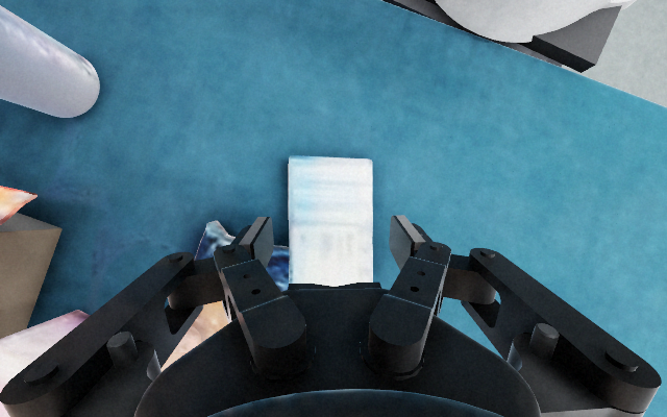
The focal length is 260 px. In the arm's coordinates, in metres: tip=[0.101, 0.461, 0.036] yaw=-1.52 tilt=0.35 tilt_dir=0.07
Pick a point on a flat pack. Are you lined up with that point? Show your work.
Flat pack: pixel (341, 188)
Spot straight below the gripper: (331, 229)
Offset right in the image ≈ 0.006 m
Offset up in the image ≈ 0.027 m
Image right, in the arm's axes = (cos(yaw), sin(yaw)) = (cos(-1.52), sin(-1.52)) = (0.051, -0.999)
Image up, in the arm's axes = (-sin(yaw), cos(yaw)) = (0.999, 0.051)
Move = offset right × image right + offset up × image up = 0.006 × (0.051, -0.999) + 0.027 × (0.999, 0.051) = (0.027, -0.005) m
New position = tip + move = (0.101, 0.461) + (0.027, -0.005) = (0.128, 0.456) m
Length of the move = √(0.027² + (-0.005)²) = 0.027 m
Lined up (within 0.02 m)? 0.027 ≥ 0.02, so no
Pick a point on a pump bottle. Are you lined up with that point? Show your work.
Pump bottle: pixel (32, 70)
Spot straight below the gripper: (331, 229)
Offset right in the image ≈ -0.162 m
Offset up in the image ≈ 0.089 m
Image right, in the arm's axes = (cos(yaw), sin(yaw)) = (cos(-1.52), sin(-1.52)) = (0.051, -0.999)
Image up, in the arm's axes = (-sin(yaw), cos(yaw)) = (0.999, 0.051)
Move = offset right × image right + offset up × image up = -0.162 × (0.051, -0.999) + 0.089 × (0.999, 0.051) = (0.081, 0.166) m
New position = tip + move = (0.101, 0.461) + (0.081, 0.166) = (0.182, 0.627) m
Length of the move = √(0.081² + 0.166²) = 0.185 m
Lined up (within 0.02 m)? 0.185 ≥ 0.02, so no
